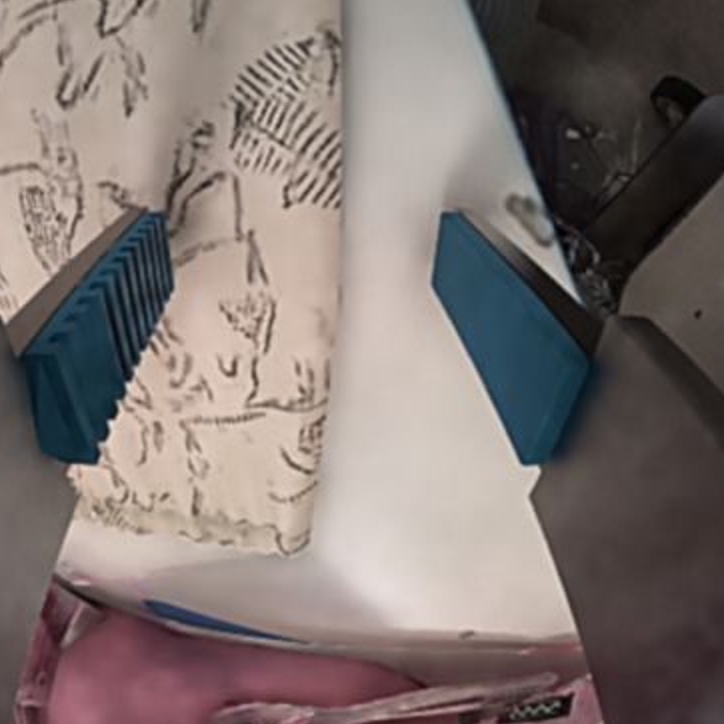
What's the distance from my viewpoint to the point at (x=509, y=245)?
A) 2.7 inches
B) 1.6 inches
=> A)
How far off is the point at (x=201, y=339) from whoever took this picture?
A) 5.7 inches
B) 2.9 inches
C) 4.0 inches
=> C)
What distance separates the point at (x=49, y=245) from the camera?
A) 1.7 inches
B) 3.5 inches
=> B)
